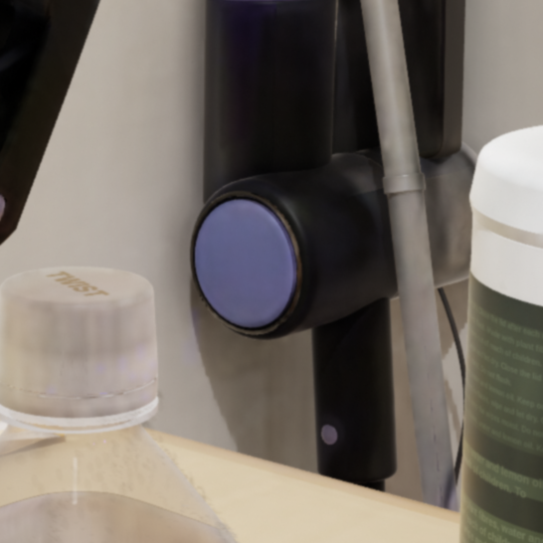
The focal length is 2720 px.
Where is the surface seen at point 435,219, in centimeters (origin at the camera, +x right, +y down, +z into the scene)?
(10.6, -3.4, 176.0)

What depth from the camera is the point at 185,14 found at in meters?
1.710

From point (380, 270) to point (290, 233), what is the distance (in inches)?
3.34

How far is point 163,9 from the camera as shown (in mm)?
1692

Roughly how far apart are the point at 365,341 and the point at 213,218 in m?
0.133

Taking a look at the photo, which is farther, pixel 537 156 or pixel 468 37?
pixel 468 37

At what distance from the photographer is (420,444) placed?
170.4cm

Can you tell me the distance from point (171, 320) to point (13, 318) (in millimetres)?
1242

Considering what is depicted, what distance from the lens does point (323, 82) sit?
5.607ft

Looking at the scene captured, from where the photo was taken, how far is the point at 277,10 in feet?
5.502

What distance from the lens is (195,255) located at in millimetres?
1715

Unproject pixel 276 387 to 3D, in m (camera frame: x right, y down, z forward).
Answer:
(0.004, 0.079, 1.855)

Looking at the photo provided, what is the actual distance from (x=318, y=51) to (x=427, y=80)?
9.7cm

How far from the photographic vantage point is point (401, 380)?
191.2 cm

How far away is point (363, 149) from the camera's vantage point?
180.7cm

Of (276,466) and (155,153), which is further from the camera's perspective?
(155,153)

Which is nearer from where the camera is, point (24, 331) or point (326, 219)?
point (24, 331)

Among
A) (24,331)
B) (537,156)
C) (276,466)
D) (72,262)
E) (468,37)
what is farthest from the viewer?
(468,37)

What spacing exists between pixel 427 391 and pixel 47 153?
0.279 m

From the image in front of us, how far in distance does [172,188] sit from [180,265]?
5.3cm

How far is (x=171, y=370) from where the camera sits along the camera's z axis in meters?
1.761

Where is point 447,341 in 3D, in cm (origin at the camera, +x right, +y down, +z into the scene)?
(12.1, 4.8, 188.1)

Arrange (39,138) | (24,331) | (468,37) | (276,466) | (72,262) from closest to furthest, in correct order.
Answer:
(39,138), (24,331), (276,466), (72,262), (468,37)
